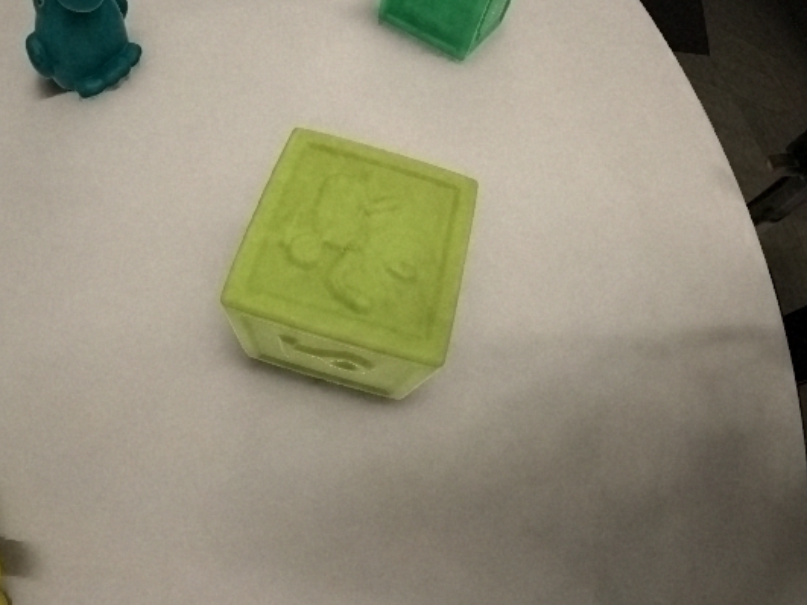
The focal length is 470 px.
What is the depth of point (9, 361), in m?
0.13
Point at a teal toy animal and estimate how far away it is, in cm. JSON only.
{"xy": [84, 28], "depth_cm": 15.1}
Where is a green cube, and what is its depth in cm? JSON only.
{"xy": [456, 11], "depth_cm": 19.5}
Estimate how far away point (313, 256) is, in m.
0.11
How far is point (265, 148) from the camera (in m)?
0.18
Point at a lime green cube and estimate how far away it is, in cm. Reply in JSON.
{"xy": [341, 227], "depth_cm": 11.2}
